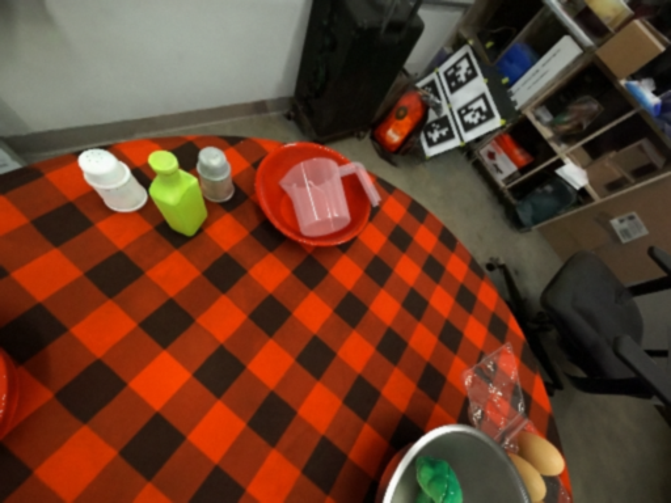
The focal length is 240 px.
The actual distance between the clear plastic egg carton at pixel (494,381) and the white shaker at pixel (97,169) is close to 53.7cm.
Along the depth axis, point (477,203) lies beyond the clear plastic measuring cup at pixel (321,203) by 145.5cm.
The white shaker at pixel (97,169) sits 23.3cm from the camera.
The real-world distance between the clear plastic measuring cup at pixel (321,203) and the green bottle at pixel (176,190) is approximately 15.4cm.
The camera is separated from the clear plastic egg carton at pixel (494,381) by 33.7cm.
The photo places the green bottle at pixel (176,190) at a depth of 23.2cm.
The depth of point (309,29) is 103.0cm.
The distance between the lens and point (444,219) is 157.9cm.
